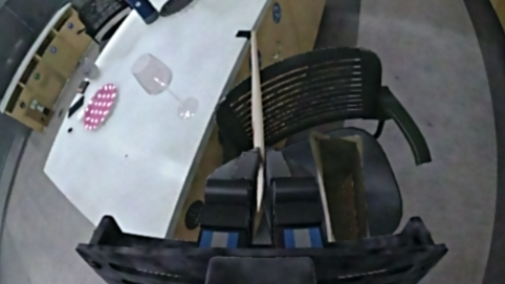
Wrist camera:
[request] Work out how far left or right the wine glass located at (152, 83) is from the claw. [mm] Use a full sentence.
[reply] To line the gripper up with the wine glass located at (152, 83), it needs to move 261 millimeters to the left.
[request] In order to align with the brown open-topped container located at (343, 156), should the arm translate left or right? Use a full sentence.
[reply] With respect to the fingers, the brown open-topped container located at (343, 156) is located on the right.
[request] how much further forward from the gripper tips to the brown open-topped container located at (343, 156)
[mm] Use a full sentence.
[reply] The approach-axis offset between the TCP and the brown open-topped container located at (343, 156) is 271 millimeters.
